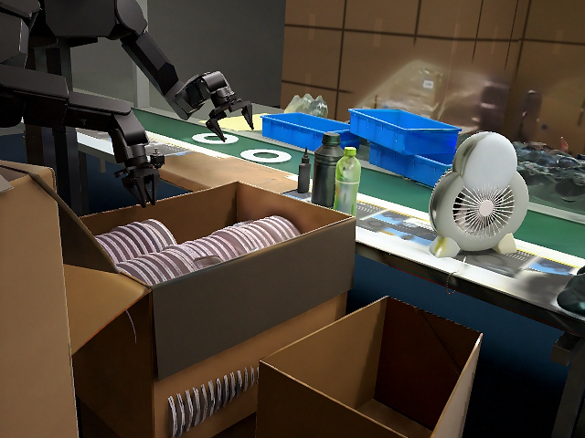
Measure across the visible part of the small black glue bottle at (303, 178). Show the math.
Actual size ≈ 9.5 cm
Opposite edges: (302, 193), (305, 163)
Size in pixels = √((305 - 302)² + (193 - 163)²) = 30 px
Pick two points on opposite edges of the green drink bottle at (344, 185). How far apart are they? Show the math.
Actual size ≈ 6.1 cm
Opposite edges: (335, 184), (358, 187)
Size in pixels = √((358 - 335)² + (187 - 184)²) = 23 px
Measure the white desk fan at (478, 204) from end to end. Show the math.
Actual size ≈ 28.9 cm
Opposite edges: (478, 133), (478, 250)
Size in pixels = 250 - 133 = 117 px
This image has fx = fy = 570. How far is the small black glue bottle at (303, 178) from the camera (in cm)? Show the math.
Depth = focal length × actual size / size in pixels = 570 × 9.5 / 30 = 180.5 cm
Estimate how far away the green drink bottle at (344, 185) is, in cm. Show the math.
Depth = focal length × actual size / size in pixels = 570 × 6.1 / 23 = 151.2 cm
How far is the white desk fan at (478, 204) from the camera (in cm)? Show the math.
Depth = focal length × actual size / size in pixels = 570 × 28.9 / 117 = 140.8 cm
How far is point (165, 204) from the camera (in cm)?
150.7
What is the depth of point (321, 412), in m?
1.050
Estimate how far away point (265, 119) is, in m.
2.517
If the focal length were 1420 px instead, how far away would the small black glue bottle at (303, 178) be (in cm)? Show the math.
Depth = focal length × actual size / size in pixels = 1420 × 9.5 / 30 = 449.7 cm
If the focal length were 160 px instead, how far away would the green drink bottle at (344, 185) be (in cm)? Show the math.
Depth = focal length × actual size / size in pixels = 160 × 6.1 / 23 = 42.4 cm
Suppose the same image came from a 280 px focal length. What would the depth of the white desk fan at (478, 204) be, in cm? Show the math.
Depth = focal length × actual size / size in pixels = 280 × 28.9 / 117 = 69.2 cm
